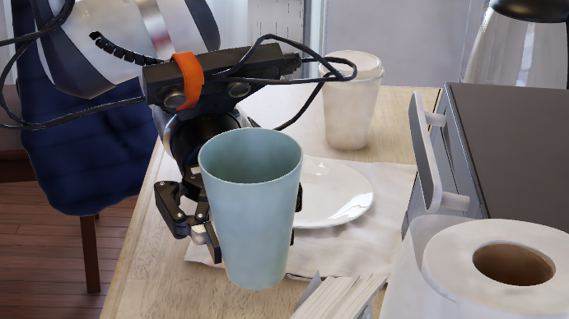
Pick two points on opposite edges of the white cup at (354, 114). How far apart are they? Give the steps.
Actual span ≈ 6.7 cm
Opposite edges: (324, 117), (373, 113)
Span in the image = sqrt((373 - 324)^2 + (117 - 113)^2) = 49 px
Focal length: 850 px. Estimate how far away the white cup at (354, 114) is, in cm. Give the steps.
Depth = focal length * actual span / span in the image = 850 * 6.7 / 49 = 116.2 cm
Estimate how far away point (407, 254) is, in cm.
47.4
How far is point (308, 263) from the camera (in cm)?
92.5
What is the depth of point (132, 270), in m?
0.908
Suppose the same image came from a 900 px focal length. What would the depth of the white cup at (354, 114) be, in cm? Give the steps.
Depth = focal length * actual span / span in the image = 900 * 6.7 / 49 = 123.1 cm
